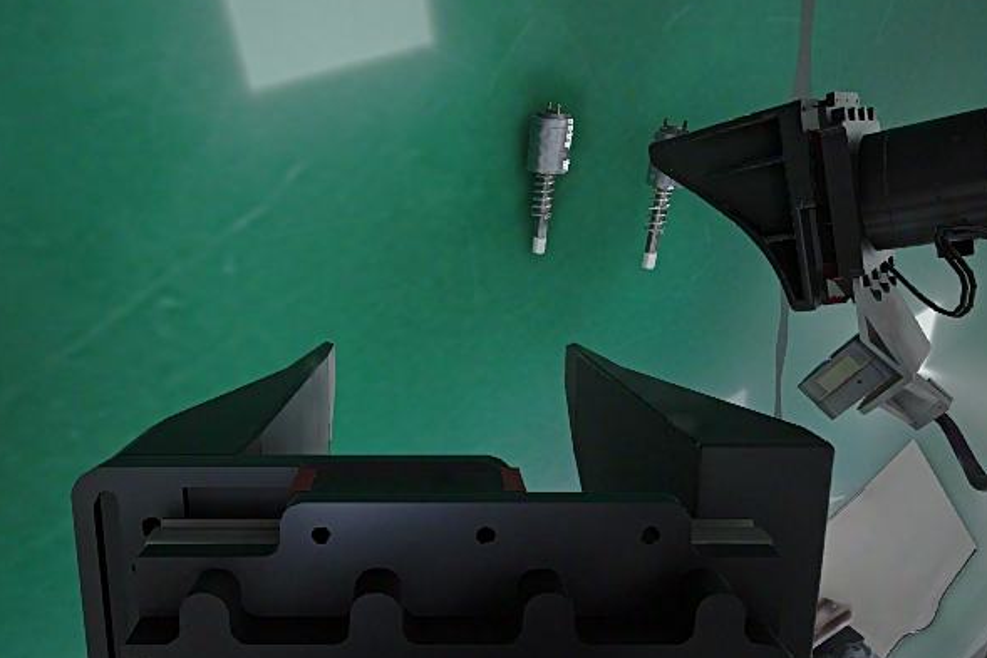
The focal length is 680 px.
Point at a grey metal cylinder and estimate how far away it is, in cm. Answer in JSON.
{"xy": [555, 148], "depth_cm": 38.5}
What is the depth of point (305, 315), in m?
0.372
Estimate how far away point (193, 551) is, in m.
0.085
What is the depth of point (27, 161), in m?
0.283
